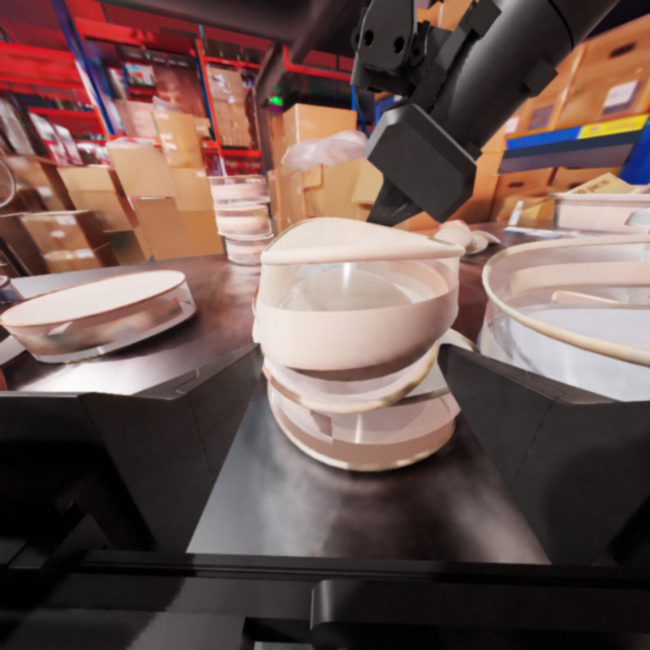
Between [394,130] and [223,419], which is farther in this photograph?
[394,130]

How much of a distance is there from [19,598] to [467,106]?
244 mm

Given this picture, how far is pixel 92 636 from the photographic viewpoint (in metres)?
0.03

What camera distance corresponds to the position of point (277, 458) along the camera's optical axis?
5.84 inches

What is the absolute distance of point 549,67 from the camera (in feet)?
0.40

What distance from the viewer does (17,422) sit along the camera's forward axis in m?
0.04

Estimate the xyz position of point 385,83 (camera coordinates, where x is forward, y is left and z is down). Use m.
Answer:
(0.148, -0.040, -0.160)

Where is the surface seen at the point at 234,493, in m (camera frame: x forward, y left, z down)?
(0.132, 0.054, 0.099)

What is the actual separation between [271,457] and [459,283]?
16.73 inches

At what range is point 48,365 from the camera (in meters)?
0.23

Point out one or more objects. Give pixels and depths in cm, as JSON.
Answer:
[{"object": "oval case", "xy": [102, 320], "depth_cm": 22.5}, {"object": "clear pink case", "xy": [348, 300], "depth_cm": 8.0}]

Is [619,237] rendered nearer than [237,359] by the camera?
No

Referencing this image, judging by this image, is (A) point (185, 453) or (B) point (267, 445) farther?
(B) point (267, 445)

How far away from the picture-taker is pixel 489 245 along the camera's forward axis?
68.3 centimetres

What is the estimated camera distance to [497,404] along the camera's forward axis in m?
0.07

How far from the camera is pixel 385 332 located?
0.08 metres

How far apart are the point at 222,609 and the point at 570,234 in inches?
47.29

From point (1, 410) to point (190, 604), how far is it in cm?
4.5
